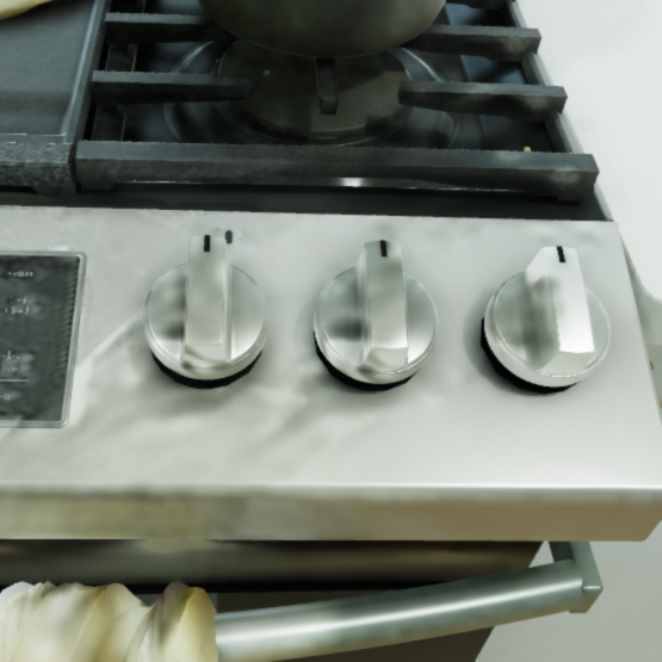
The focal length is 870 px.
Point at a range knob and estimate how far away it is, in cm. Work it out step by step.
Location: (558, 344)
Edge pixels: (520, 272), (574, 383)
Size in pixels = √((574 - 520)² + (383 - 272)²) = 123 px
Physical size ≈ 5.3 cm
Depth = focal length × physical size / size in pixels = 870 × 5.3 / 123 = 37.5 cm
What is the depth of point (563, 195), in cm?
43.2
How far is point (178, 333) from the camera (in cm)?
35.6
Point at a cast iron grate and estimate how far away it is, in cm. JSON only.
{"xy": [134, 158], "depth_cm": 40.8}
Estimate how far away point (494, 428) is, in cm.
36.9
